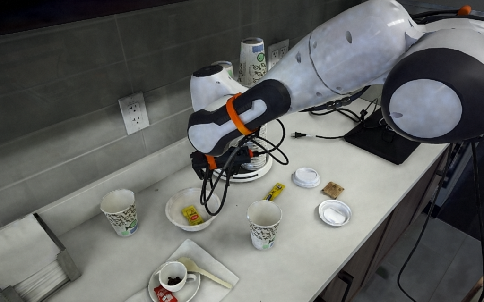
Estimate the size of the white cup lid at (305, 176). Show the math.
Actual size ≈ 9.1 cm
Edges: (293, 173), (319, 181)
Apparent size = sqrt((319 - 293)^2 + (181 - 173)^2) = 27 px
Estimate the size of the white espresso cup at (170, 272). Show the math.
Actual size ≈ 6.5 cm
Edges: (164, 265), (183, 285)
Apparent size = sqrt((183 - 164)^2 + (285 - 265)^2) = 28 px
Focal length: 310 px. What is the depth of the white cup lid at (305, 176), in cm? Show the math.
Distance from the camera = focal length * actual size / apparent size = 310 * 9.1 / 27 = 104.5 cm
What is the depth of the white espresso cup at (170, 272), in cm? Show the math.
Distance from the camera = focal length * actual size / apparent size = 310 * 6.5 / 28 = 72.0 cm
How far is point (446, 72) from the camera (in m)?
0.30
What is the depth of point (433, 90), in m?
0.31
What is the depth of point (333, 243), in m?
0.84
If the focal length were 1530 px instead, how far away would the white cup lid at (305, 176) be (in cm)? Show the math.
Distance from the camera = focal length * actual size / apparent size = 1530 * 9.1 / 27 = 515.7 cm
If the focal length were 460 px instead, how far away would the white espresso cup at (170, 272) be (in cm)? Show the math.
Distance from the camera = focal length * actual size / apparent size = 460 * 6.5 / 28 = 106.8 cm
